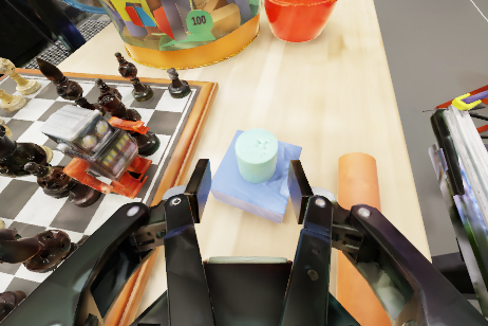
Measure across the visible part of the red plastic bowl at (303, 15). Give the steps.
Physical size ≈ 12.1 cm
Endpoints: (264, 5), (335, 5)
Apparent size = 335 - 264 = 71 px
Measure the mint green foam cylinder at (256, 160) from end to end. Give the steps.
Physical size ≈ 5.1 cm
Endpoints: (256, 128), (256, 183)
Apparent size = 183 - 128 = 55 px
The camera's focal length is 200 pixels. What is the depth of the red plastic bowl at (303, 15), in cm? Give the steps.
Distance = focal length · physical size / apparent size = 200 · 12.1 / 71 = 34.1 cm
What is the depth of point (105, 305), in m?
0.079
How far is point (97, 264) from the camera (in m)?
0.071
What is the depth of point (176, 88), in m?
0.282
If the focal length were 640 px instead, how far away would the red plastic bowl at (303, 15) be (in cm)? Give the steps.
Distance = focal length · physical size / apparent size = 640 · 12.1 / 71 = 109.1 cm
